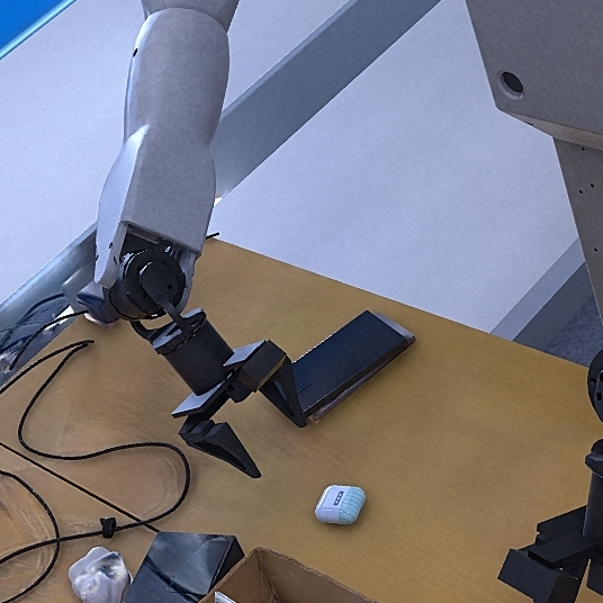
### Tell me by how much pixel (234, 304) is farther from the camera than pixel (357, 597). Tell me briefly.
That's about 0.52 m.

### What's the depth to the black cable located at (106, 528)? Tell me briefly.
1.69 m.

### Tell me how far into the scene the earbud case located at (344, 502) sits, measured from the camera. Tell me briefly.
Close to 1.60 m.

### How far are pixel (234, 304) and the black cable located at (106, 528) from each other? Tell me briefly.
It comes to 0.37 m.

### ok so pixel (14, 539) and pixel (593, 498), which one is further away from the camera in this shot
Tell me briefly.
I think pixel (14, 539).

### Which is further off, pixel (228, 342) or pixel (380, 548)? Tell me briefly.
Farther: pixel (228, 342)

